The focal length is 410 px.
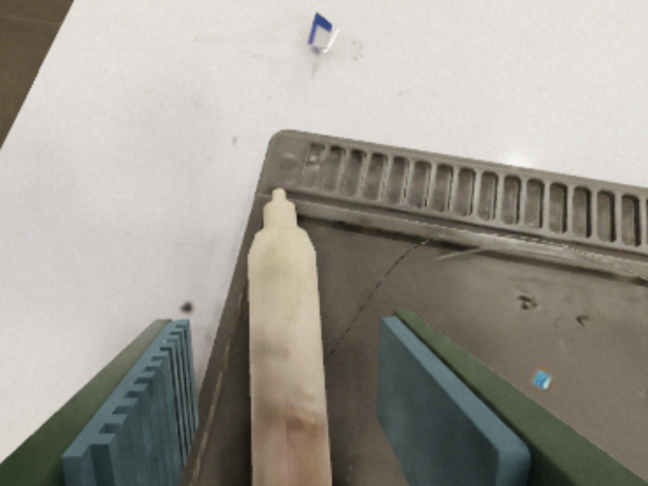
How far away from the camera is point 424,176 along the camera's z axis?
0.445 feet

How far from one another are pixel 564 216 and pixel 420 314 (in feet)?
0.170

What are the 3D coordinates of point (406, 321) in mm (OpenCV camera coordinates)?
(15, 16, 79)

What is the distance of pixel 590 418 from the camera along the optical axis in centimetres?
10.8

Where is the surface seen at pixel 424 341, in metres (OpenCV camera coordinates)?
(0.016, 0.017, 0.069)

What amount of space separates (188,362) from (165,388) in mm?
17

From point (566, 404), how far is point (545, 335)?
0.018m

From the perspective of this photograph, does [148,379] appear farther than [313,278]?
No

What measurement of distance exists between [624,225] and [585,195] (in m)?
0.013

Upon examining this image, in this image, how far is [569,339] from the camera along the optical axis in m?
0.117

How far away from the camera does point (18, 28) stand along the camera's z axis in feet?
3.753

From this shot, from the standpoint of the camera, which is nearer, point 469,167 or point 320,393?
point 320,393

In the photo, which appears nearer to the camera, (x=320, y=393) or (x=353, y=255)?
(x=320, y=393)

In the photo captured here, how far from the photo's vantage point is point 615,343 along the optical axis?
0.387ft

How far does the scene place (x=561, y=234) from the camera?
12.8 cm

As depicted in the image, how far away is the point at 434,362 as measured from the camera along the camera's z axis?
62mm

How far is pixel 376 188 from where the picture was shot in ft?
0.434
